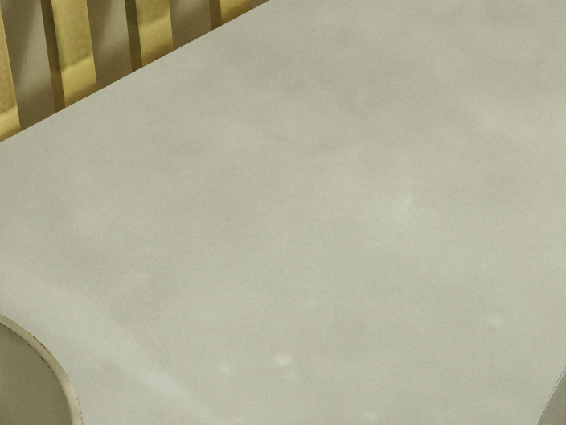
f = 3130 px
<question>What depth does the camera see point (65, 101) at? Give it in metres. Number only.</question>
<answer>1.66</answer>
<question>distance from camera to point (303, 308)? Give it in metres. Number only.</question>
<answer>1.50</answer>
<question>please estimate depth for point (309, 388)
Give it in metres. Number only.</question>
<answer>1.46</answer>
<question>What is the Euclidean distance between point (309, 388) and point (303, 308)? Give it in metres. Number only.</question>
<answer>0.05</answer>
